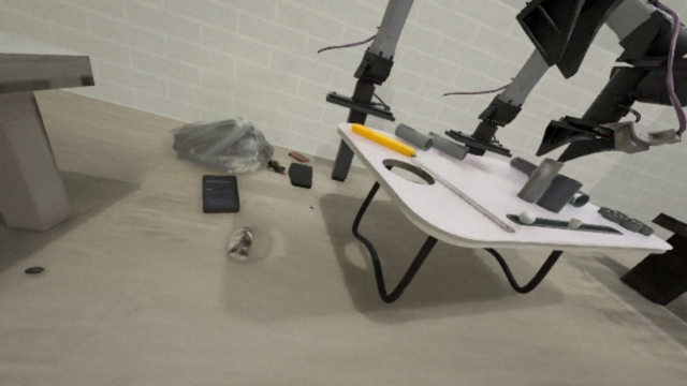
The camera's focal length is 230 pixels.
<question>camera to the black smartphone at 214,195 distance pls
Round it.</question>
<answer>56 cm.</answer>
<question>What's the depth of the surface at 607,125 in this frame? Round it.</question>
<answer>45 cm.</answer>
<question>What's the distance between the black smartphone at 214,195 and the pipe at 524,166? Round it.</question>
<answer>81 cm.</answer>
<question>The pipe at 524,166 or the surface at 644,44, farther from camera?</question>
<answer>The pipe at 524,166.</answer>
